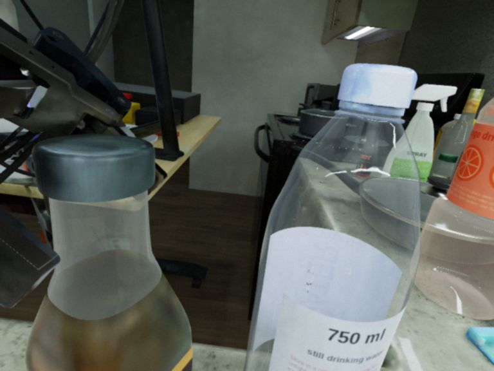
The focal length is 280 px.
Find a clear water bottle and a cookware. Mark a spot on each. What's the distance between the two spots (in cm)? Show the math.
Clear water bottle: at (328, 272), depth ~ 11.9 cm
Cookware: at (329, 113), depth ~ 104.7 cm
Difference in the image plane ~ 41.5 cm
Depth difference = 104.7 - 11.9 = 92.8 cm
Distance = sqrt(difference in the image plane**2 + depth difference**2) = sqrt(41.5**2 + 92.8**2) = 101.7 cm
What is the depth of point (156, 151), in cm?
64.0
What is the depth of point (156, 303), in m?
0.126
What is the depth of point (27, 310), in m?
1.265
